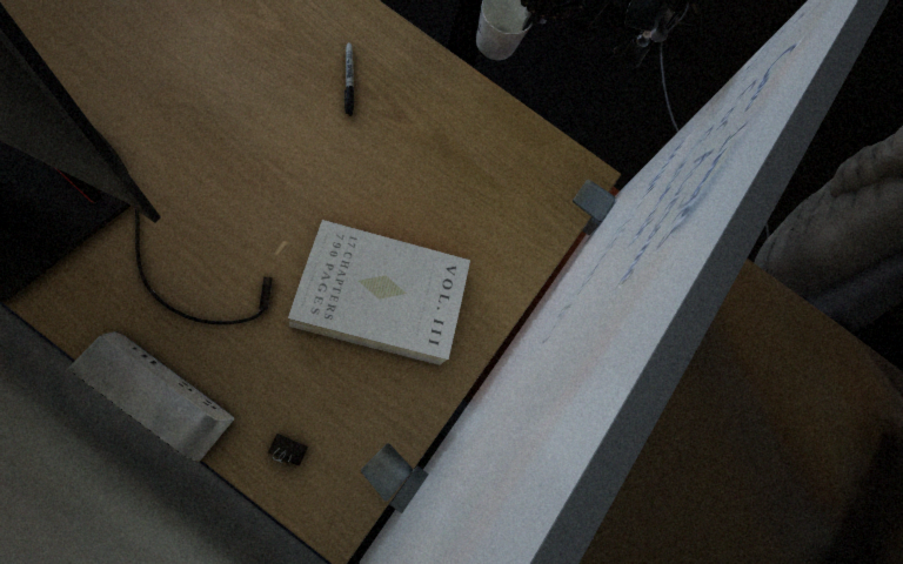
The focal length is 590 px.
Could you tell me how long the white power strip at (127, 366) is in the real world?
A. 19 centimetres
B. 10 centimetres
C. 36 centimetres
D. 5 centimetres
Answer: A. 19 centimetres
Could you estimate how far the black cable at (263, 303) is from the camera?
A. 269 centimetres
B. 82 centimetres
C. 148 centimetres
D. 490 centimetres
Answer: B. 82 centimetres
